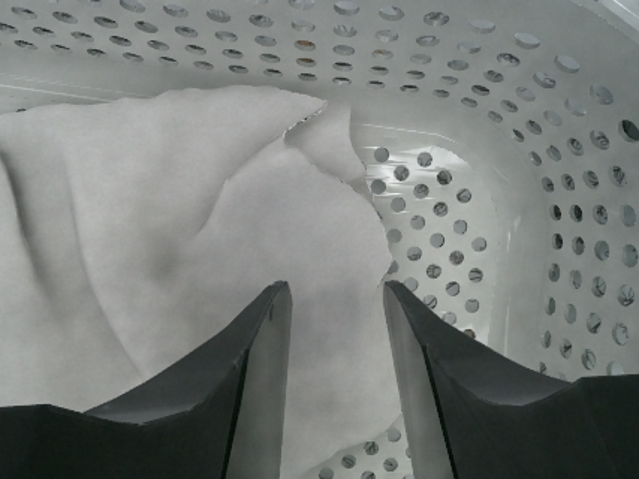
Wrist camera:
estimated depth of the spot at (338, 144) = 18.7 centimetres
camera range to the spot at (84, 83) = 19.5 centimetres
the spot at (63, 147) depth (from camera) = 18.3 centimetres
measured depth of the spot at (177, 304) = 18.6 centimetres
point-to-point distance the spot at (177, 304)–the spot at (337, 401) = 7.5 centimetres
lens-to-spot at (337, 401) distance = 19.8 centimetres
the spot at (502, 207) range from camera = 20.0 centimetres
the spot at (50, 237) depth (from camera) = 19.5 centimetres
